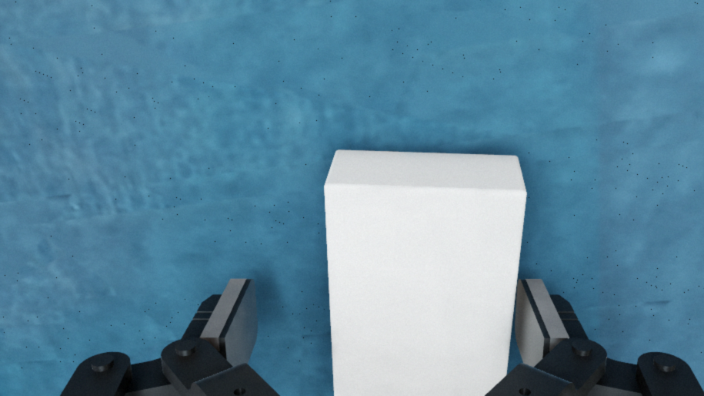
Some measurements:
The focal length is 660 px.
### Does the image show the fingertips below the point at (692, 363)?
No.

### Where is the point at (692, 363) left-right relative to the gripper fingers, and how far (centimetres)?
Roughly 10.9 centimeters to the right for the point at (692, 363).

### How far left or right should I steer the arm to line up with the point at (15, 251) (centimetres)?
Estimate: 13.0 centimeters to the left.

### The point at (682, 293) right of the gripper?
yes

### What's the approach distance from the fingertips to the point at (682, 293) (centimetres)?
0.5 centimeters.

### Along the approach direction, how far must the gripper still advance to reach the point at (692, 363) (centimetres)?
It's 1.0 centimeters.

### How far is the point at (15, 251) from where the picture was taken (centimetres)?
22.9 centimeters from the camera.

